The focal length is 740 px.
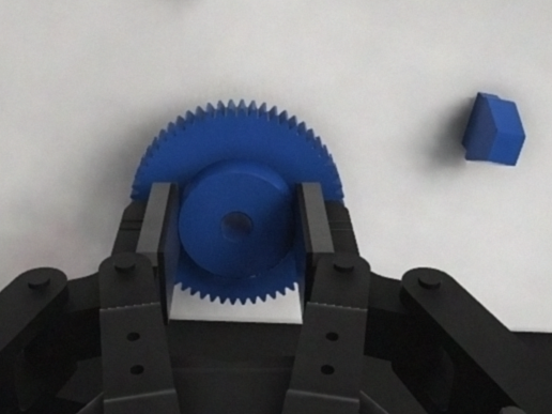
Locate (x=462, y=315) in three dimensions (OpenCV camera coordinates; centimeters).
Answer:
(3.8, 2.2, 15.5)

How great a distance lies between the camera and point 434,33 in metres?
0.231

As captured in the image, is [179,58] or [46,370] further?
[179,58]

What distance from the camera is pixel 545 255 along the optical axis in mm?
269

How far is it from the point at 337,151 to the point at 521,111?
0.201ft

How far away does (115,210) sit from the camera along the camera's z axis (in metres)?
0.251

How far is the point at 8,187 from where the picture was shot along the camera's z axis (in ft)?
0.803

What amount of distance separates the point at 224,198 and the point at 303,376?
8.1cm

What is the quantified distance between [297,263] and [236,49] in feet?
0.240

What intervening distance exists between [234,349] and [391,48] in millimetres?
129

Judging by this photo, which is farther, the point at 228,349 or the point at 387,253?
the point at 228,349

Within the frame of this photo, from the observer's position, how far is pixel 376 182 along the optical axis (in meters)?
0.252

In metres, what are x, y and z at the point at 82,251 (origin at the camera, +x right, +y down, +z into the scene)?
(-0.068, 0.016, 0.257)

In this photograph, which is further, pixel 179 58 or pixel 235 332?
pixel 235 332

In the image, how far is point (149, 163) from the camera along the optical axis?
20.9 centimetres

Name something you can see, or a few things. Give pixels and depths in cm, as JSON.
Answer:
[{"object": "blue block", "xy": [495, 120], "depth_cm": 22.2}]

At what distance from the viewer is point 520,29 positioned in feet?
0.762

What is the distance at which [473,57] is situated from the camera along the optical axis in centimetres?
23.5
